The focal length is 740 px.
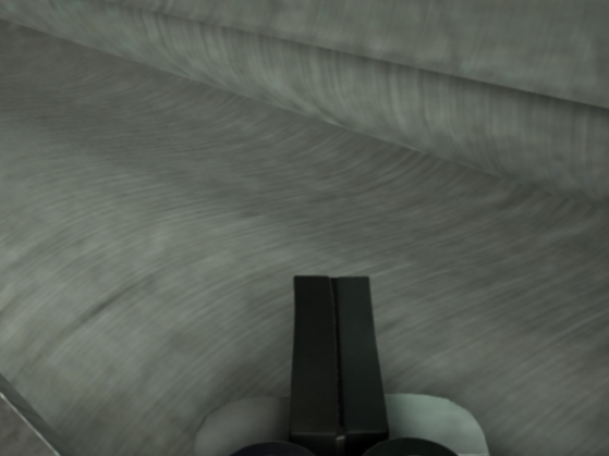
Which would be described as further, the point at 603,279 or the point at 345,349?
the point at 603,279

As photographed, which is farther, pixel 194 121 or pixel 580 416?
pixel 194 121

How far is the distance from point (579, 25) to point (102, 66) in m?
0.322

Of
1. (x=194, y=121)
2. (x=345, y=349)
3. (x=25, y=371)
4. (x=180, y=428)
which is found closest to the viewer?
(x=345, y=349)

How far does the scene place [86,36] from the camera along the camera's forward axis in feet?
0.664

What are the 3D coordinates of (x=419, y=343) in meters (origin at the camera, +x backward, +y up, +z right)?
(-0.137, -0.022, 0.022)

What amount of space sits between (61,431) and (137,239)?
0.055 meters

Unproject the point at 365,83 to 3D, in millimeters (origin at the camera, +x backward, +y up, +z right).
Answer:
(-126, 25, 10)

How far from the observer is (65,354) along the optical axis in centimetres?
15.3

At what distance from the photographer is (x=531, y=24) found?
97 mm

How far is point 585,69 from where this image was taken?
0.092 m

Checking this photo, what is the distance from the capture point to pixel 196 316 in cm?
15.0

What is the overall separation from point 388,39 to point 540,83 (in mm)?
27

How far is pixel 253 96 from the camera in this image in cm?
16.3

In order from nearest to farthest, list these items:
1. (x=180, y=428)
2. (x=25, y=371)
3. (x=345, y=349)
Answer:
1. (x=345, y=349)
2. (x=180, y=428)
3. (x=25, y=371)

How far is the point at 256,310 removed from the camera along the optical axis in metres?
0.149

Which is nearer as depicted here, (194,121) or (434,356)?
(434,356)

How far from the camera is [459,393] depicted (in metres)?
0.122

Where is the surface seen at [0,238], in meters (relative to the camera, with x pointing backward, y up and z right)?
(-0.195, -0.003, -0.080)

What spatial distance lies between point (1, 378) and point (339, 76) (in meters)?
0.111

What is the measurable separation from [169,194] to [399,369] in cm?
10.5

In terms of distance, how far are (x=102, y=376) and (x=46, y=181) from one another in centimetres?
9.5

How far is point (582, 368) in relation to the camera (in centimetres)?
13.0
